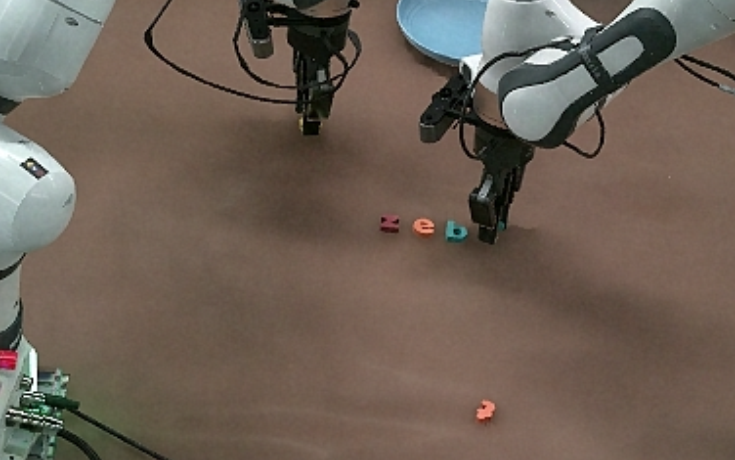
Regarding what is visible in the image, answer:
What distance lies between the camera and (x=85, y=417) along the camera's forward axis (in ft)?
10.644

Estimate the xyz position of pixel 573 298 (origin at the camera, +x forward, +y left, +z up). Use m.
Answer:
(3.556, -0.246, -0.082)

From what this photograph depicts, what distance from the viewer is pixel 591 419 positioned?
339.1cm

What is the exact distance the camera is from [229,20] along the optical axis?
393.4cm

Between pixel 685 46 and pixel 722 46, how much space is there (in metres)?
0.801

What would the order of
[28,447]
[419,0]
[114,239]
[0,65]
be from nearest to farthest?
[0,65] → [28,447] → [114,239] → [419,0]

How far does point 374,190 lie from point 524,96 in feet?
1.395

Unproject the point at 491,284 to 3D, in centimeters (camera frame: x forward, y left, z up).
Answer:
(356.2, -14.8, -6.5)

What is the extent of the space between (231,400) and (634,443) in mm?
457

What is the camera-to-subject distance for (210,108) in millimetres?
3781

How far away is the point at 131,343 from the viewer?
3421 mm

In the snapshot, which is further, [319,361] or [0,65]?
[319,361]

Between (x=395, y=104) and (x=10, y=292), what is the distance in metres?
0.809

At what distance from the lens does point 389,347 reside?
3.457m

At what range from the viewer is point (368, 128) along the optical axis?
3.780 metres

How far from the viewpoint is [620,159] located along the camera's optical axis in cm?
377.8

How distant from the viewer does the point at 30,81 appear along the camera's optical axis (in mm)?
3041

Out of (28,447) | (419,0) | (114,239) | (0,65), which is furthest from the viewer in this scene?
(419,0)

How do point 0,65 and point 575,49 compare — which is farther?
point 575,49

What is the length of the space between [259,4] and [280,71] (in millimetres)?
243

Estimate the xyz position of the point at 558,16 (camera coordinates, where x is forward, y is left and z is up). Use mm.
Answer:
(3369, -215, 241)

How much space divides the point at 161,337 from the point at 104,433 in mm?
175

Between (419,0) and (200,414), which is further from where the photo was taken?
(419,0)
